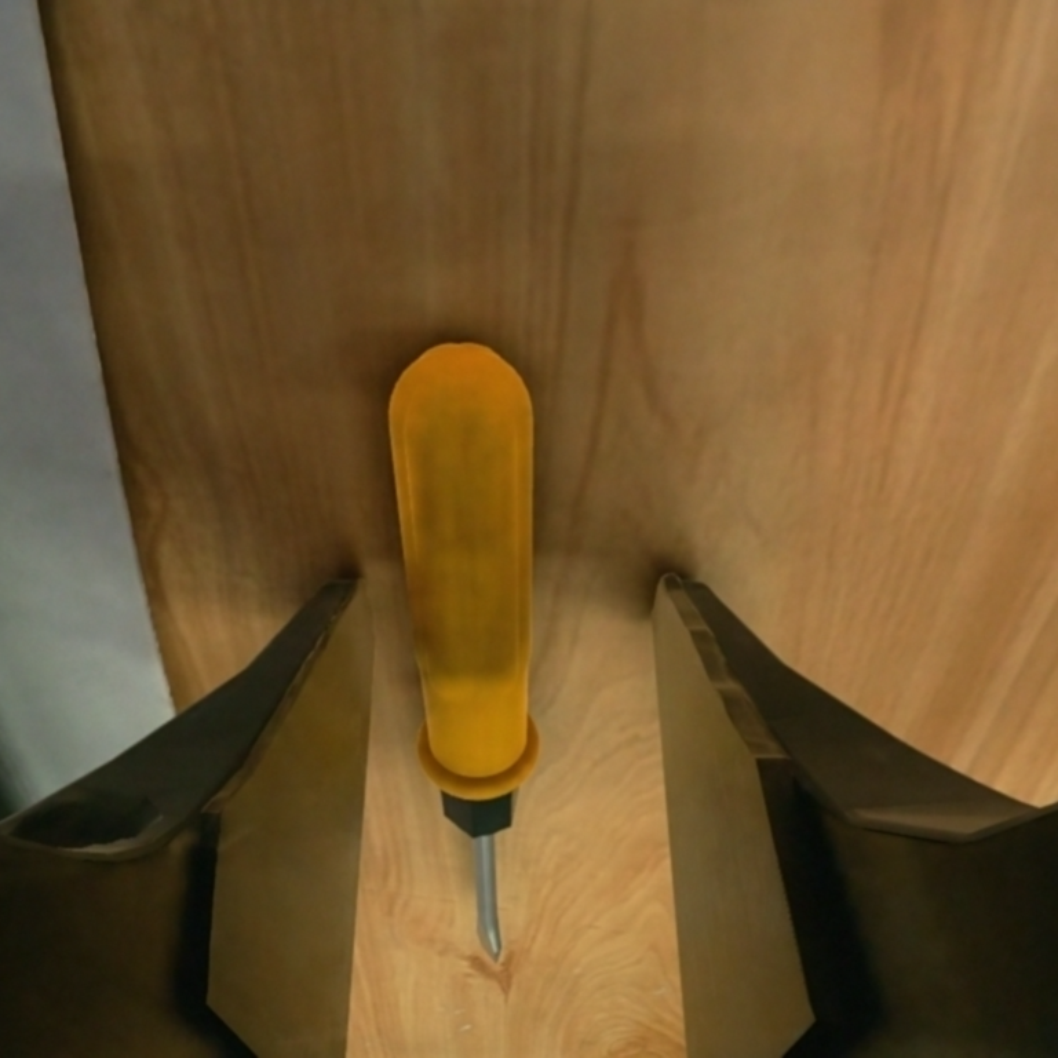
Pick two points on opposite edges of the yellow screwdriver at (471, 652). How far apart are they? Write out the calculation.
True size ≈ 1.6 cm
Opposite edges: (416, 656), (531, 649)
Size in the image = √((531 - 416)² + (656 - 649)²) = 115 px
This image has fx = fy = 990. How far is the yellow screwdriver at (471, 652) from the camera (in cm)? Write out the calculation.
Depth = focal length · true size / size in the image = 990 · 1.6 / 115 = 13.8 cm
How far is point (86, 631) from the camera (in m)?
0.143
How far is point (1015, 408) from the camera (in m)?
0.126
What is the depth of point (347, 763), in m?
0.126
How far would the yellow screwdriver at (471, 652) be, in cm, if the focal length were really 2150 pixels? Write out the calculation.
Depth = focal length · true size / size in the image = 2150 · 1.6 / 115 = 29.9 cm
